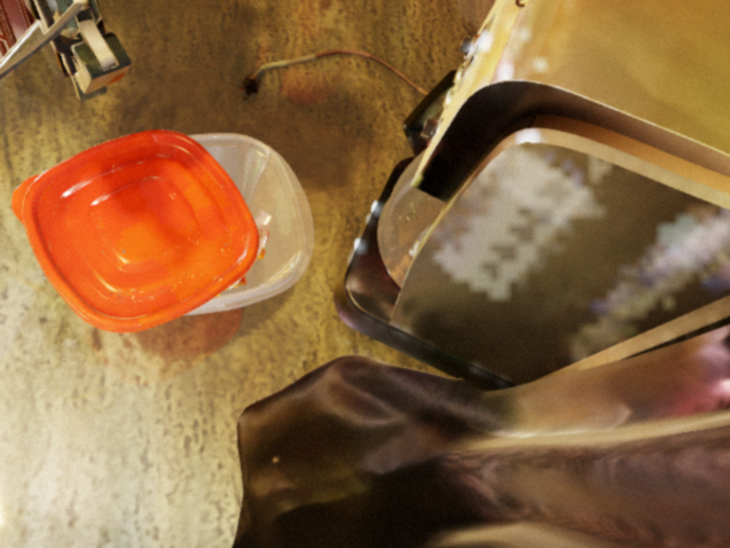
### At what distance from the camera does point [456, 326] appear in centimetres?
50.6 cm

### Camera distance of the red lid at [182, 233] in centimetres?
48.0 cm

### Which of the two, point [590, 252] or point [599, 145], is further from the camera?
point [590, 252]

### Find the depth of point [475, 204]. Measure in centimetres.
35.8 cm

